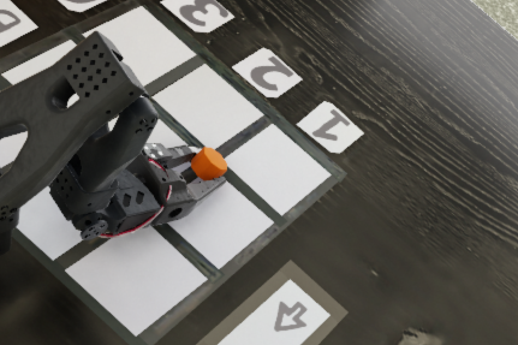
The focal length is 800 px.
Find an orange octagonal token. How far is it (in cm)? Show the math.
Position in the image: (213, 162)
Endpoints: (197, 153), (220, 176)
Size in pixels = √((220 - 197)² + (176 - 153)²) = 33 px
Actual size ≈ 3.1 cm
Depth = focal length · actual size / size in pixels = 800 · 3.1 / 33 = 75.2 cm
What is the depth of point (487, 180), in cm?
97.0
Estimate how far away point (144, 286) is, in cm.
72.2
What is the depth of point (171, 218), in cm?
73.4
